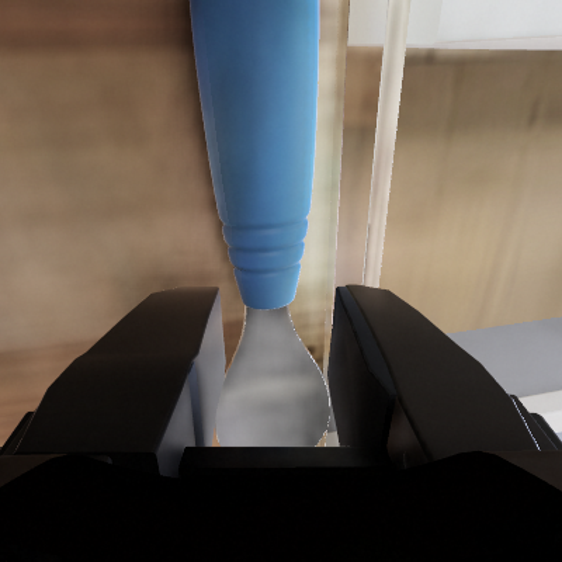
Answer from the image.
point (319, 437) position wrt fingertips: 1.3 cm right, then 4.4 cm down, then 0.6 cm forward
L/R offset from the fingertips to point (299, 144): 0.4 cm right
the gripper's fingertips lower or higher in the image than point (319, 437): higher
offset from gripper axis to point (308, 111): 0.6 cm right, then 4.1 cm up
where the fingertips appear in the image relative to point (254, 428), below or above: above
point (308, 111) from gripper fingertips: 4.2 cm
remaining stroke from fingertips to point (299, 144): 0.5 cm
